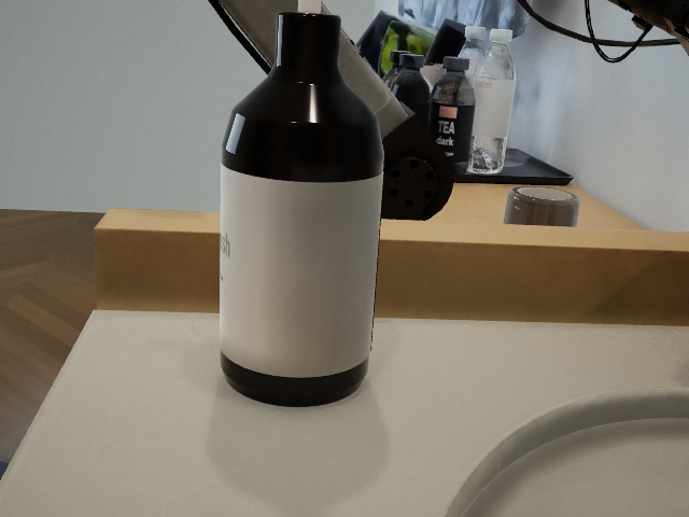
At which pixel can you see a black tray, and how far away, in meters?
(524, 171), 1.275 meters

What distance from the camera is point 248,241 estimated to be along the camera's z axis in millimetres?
277

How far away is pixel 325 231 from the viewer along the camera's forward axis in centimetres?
27.2

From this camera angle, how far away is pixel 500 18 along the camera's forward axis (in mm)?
1325

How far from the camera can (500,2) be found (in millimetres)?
1325

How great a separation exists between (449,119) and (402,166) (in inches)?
26.31

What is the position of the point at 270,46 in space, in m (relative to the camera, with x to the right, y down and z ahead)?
(-0.049, -0.140, 0.521)

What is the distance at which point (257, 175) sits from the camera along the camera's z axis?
0.878ft

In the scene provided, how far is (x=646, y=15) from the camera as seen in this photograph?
20.31 inches

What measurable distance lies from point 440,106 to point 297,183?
3.106ft

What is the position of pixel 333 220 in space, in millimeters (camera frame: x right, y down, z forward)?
(-4, -13, 272)

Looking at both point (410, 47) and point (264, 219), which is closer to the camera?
point (264, 219)

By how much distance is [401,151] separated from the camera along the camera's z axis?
539mm

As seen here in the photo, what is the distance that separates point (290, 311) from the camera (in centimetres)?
27.9

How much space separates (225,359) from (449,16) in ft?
5.033

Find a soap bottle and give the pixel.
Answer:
(290,275)

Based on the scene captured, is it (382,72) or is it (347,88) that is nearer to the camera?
(347,88)

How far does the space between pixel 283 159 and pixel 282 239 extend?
28 millimetres

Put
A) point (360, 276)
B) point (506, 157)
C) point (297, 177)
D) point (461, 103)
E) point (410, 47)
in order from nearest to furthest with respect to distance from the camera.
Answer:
point (297, 177)
point (360, 276)
point (461, 103)
point (506, 157)
point (410, 47)
